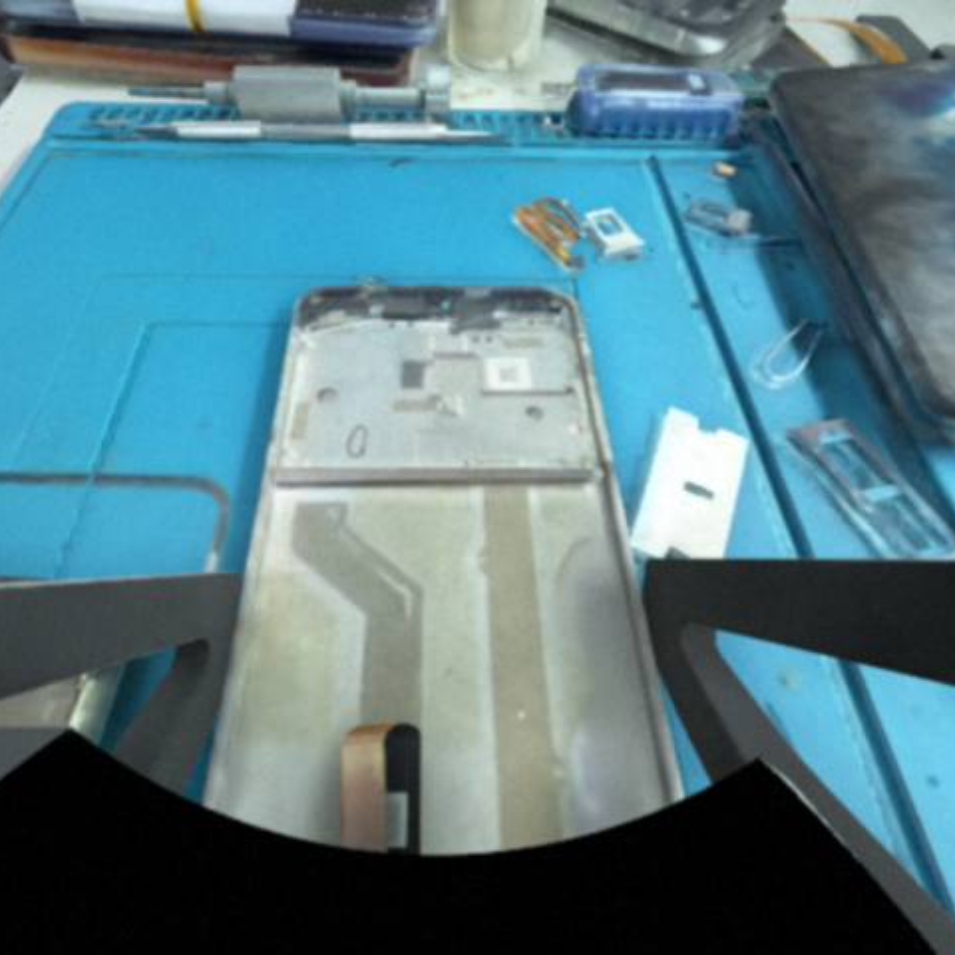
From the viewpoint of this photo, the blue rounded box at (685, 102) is 16.9 cm away.
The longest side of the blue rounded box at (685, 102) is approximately 7.0 cm.
